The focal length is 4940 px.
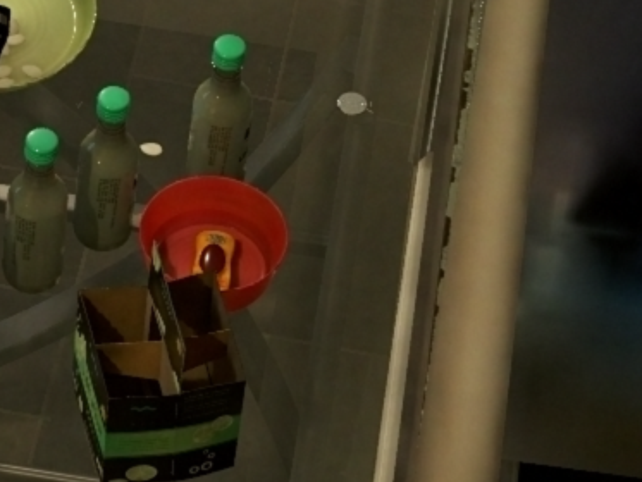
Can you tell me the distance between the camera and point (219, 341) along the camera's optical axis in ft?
12.577

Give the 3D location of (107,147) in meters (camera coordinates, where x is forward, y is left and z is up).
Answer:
(3.917, 0.169, 0.074)

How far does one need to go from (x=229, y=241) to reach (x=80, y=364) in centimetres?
19.6

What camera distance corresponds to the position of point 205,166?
401.6cm

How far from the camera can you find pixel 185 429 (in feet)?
12.509

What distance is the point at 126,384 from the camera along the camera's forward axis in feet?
12.857

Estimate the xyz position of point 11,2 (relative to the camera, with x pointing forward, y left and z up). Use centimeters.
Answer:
(416.3, 26.1, 20.1)

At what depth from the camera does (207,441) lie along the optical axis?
12.583ft

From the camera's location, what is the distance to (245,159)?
158.64 inches

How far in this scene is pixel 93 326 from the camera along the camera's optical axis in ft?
12.698

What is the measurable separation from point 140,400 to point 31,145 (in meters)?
0.228

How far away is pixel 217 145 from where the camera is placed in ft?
13.102
